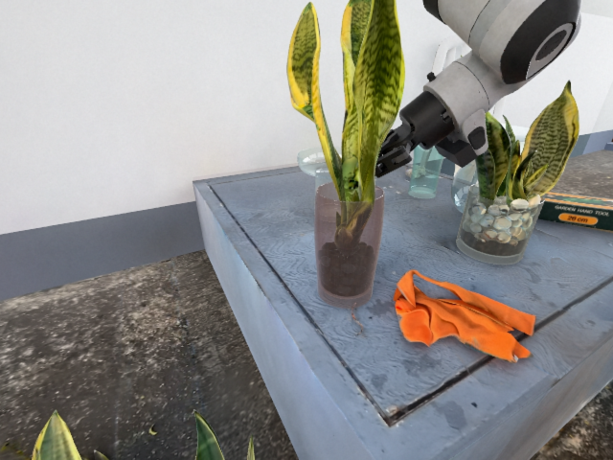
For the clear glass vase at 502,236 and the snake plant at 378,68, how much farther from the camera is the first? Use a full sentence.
The difference in camera distance, the clear glass vase at 502,236 minus the snake plant at 378,68, is 288 mm.
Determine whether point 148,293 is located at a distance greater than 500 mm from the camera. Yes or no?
yes
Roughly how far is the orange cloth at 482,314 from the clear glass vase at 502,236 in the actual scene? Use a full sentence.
The direct distance between the orange cloth at 482,314 and the clear glass vase at 502,236 works out to 205 mm.
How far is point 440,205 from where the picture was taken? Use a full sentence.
Looking through the camera, point 440,205 is about 902 mm away.
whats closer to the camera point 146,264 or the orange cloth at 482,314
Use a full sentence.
Between point 146,264 and the orange cloth at 482,314, the one closer to the camera is the orange cloth at 482,314.
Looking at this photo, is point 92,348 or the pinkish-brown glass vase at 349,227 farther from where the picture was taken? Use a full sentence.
Of the two, point 92,348 and the pinkish-brown glass vase at 349,227, the farther is point 92,348.
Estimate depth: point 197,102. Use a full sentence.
The camera sees point 197,102 at a depth of 1036 mm.
